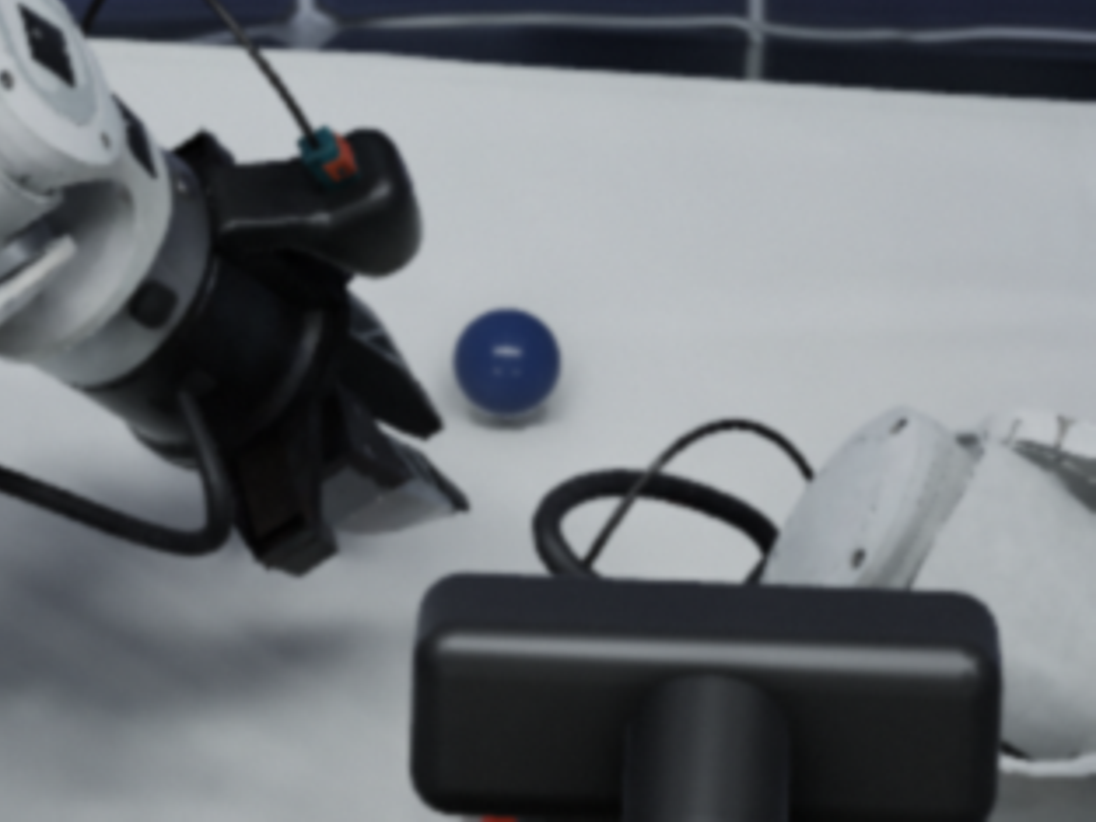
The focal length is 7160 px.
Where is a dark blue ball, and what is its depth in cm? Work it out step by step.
Position in the image: (484, 362)
Endpoints: (451, 362), (560, 362)
Size in pixels = 560 - 451 = 109 px
True size: about 3.4 cm
Depth = focal length * true size / size in pixels = 7160 * 3.4 / 109 = 223.3 cm
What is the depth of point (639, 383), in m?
2.296
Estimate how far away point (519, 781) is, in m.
1.502
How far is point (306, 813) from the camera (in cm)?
219.4
